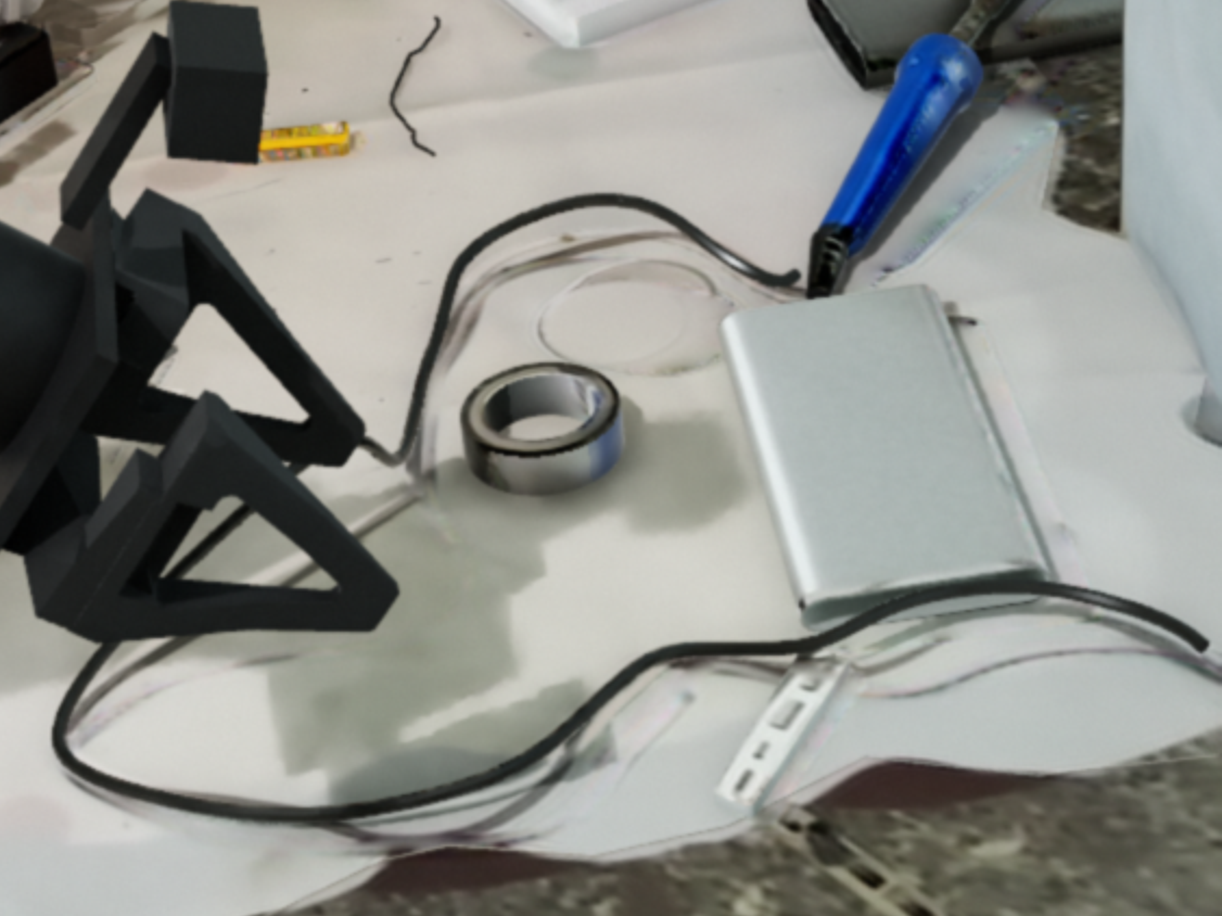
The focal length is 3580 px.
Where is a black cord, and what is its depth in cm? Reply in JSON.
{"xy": [726, 647], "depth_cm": 103.3}
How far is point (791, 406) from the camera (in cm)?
110.9
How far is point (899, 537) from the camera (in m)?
1.052
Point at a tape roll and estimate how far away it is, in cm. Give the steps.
Position in the image: (478, 424)
Opposite edges: (462, 438), (622, 420)
Apparent span = sqrt((622 - 462)^2 + (438 - 420)^2) = 161 px
Actual span ≈ 5.0 cm
Distance from the camera = focal length * actual span / apparent span = 3580 * 5.0 / 161 = 111.2 cm
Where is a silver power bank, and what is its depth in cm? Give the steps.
Position in the image: (838, 435)
Opposite edges: (762, 484), (987, 419)
Apparent span = sqrt((987 - 762)^2 + (484 - 419)^2) = 234 px
Actual span ≈ 7.3 cm
Distance from the camera = focal length * actual span / apparent span = 3580 * 7.3 / 234 = 111.7 cm
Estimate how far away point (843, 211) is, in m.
1.189
